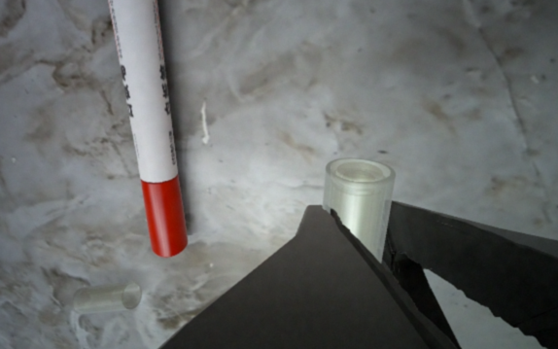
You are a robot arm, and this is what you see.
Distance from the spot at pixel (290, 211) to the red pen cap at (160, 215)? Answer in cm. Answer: 5.7 centimeters.
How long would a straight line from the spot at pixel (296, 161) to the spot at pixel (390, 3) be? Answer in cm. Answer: 6.5 centimeters.
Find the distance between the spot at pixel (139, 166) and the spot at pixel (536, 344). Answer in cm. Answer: 19.6 centimeters.
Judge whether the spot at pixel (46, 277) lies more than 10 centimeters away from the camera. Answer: Yes.
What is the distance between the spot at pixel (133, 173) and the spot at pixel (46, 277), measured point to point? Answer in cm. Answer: 11.0 centimeters.
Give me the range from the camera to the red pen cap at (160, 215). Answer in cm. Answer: 13.4 centimeters.
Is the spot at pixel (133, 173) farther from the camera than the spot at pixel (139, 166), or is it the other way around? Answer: The spot at pixel (133, 173).
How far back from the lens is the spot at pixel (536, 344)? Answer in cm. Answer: 14.4 centimeters.
